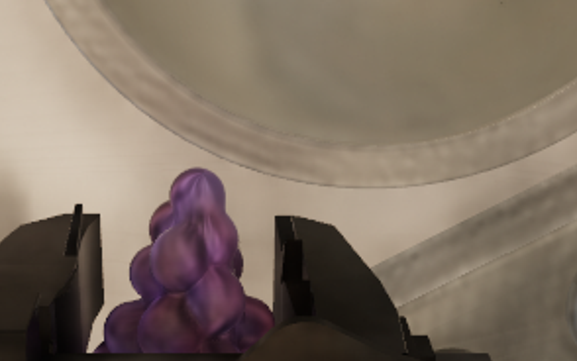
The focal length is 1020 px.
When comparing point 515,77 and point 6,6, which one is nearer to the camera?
point 6,6

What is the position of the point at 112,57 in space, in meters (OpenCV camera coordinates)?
(-0.038, -0.026, 0.218)

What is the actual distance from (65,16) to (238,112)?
4.3cm

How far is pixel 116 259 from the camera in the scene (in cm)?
23.8

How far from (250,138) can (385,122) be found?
3.3 centimetres

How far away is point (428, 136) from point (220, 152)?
0.155 ft

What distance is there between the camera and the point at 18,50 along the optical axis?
217 millimetres

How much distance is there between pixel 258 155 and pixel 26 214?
55 millimetres

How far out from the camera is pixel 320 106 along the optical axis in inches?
9.49

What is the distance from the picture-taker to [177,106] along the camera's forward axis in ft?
0.73

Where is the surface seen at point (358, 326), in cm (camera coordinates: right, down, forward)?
(1.0, 2.2, 15.2)

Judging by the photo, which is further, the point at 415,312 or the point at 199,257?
the point at 415,312

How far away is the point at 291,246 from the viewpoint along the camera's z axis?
0.583 ft

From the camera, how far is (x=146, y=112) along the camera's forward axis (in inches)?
8.80

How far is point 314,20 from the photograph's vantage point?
259 millimetres

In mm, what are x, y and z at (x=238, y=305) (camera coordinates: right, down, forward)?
(-9, 21, 176)

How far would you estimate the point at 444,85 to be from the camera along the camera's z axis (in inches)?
9.69

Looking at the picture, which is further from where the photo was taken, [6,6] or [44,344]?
[6,6]

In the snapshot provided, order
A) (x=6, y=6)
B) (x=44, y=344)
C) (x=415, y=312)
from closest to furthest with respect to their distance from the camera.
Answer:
(x=44, y=344) < (x=6, y=6) < (x=415, y=312)

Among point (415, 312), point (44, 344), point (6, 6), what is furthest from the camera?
point (415, 312)

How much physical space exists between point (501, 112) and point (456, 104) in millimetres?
12

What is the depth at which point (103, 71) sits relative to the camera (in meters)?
0.22

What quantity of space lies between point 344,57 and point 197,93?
4.7 centimetres
